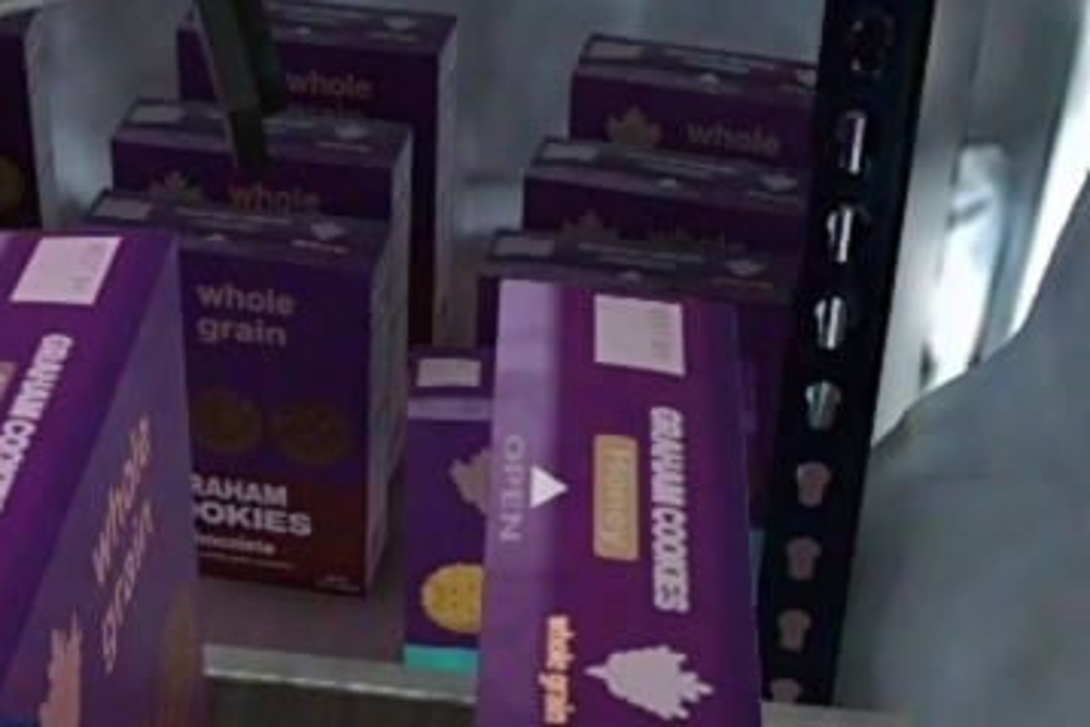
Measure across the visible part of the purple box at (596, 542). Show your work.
Actual span ~ 4.6 cm
Edges: (484, 536), (751, 552)
Apparent span = sqrt((751 - 484)**2 + (552 - 536)**2) = 267 px
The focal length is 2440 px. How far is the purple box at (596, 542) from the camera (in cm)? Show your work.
Distance = focal length * actual span / apparent span = 2440 * 4.6 / 267 = 42.0 cm
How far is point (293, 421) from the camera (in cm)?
111.7
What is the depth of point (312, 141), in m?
1.139
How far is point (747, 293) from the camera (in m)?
1.022
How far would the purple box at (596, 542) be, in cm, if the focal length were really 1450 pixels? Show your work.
Distance = focal length * actual span / apparent span = 1450 * 4.6 / 267 = 25.0 cm
